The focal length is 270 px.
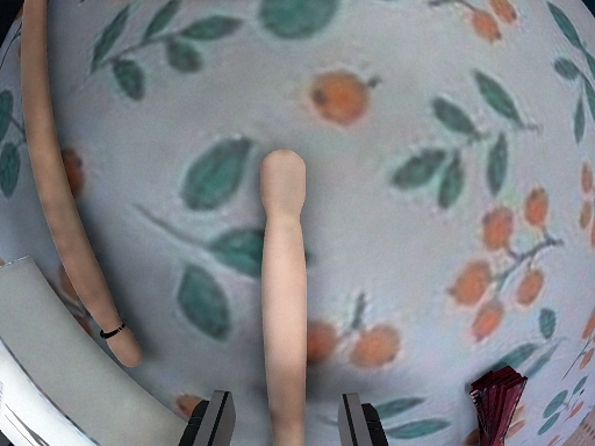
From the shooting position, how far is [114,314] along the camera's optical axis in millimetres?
98

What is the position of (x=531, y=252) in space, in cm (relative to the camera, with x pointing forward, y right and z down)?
(10.2, 11.8, 1.5)

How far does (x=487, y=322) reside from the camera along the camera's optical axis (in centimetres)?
10.8

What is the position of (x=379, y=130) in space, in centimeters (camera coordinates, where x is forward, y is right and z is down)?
(9.4, 3.0, -3.4)

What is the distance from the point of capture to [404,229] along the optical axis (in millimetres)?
100

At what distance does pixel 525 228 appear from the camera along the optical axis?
0.100m

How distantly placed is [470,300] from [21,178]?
0.242m

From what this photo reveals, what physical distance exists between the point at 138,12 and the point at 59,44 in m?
0.055

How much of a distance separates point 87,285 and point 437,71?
0.556ft

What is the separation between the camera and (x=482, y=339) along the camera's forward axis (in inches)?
4.32

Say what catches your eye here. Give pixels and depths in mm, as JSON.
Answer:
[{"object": "wooden stick", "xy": [279, 249], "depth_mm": 86}]

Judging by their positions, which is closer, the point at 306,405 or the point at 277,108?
the point at 277,108

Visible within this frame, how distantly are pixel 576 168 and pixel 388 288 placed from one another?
134 millimetres

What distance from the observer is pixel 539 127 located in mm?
91

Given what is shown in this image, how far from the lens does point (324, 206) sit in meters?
0.098

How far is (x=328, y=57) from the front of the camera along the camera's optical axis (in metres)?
0.089
